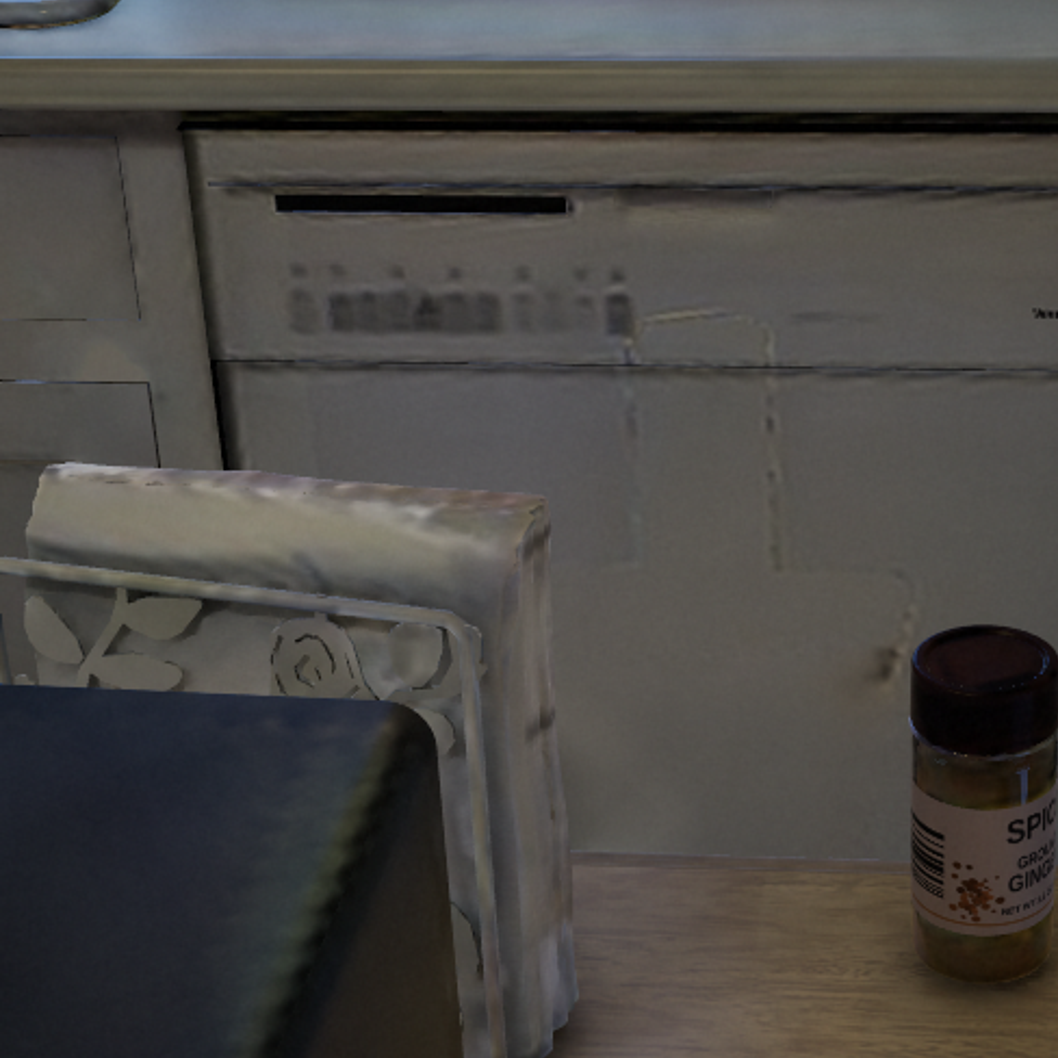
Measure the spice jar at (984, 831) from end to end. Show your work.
Physical size ≈ 11.0 cm
Edge pixels: (984, 624), (984, 984)
Size in pixels = 984 - 624 = 360 px
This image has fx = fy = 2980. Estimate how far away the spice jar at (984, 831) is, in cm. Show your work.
Distance = focal length * physical size / size in pixels = 2980 * 11.0 / 360 = 91.1 cm
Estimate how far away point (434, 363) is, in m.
1.855
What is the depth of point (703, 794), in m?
1.990
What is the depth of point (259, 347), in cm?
185.3
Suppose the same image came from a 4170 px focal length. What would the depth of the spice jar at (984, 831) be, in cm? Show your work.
Distance = focal length * physical size / size in pixels = 4170 * 11.0 / 360 = 127.4 cm
